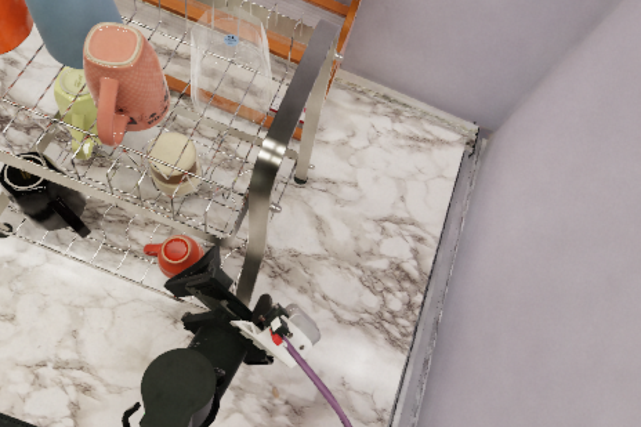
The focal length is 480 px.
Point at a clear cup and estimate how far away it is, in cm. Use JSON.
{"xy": [230, 100], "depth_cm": 45.1}
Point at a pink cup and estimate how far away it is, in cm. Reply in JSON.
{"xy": [127, 98], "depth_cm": 42.3}
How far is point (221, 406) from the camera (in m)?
0.705
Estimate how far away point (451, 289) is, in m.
0.864
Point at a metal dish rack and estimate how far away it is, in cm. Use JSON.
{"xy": [310, 90], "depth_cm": 43.2}
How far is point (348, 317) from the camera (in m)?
0.786
